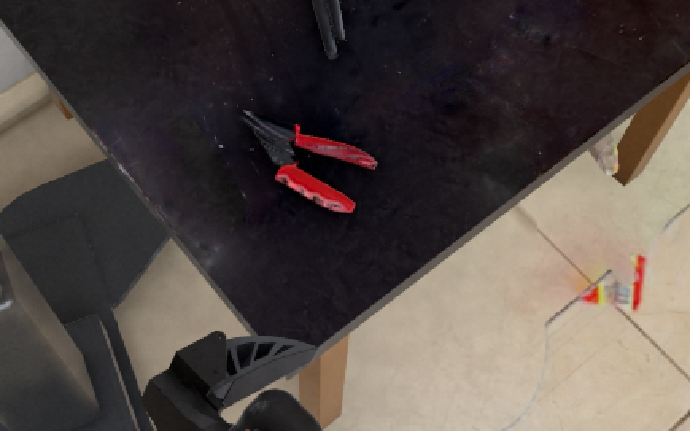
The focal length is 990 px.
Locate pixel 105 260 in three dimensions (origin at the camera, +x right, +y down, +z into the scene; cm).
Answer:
(-41.0, 7.6, 168.6)

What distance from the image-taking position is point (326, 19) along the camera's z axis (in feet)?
3.217

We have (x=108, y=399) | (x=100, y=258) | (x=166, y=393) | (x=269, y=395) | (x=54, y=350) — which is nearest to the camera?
(x=269, y=395)

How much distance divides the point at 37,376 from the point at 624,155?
3.509ft

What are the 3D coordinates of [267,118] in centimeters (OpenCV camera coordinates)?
(-7.3, -9.2, 93.1)

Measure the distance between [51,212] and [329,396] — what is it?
24.31 inches

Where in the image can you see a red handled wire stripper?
(315, 191)

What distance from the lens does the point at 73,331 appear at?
1.545 m

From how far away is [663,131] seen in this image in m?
1.673

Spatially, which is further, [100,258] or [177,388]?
[100,258]

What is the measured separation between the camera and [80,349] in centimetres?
153.4

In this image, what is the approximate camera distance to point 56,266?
1.675 meters

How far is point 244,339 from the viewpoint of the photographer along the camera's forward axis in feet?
1.689

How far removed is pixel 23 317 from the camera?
108.6cm

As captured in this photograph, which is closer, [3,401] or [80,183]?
[3,401]

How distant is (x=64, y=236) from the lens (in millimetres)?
1699

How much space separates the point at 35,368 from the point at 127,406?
12.41 inches

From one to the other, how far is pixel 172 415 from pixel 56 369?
83.9 centimetres
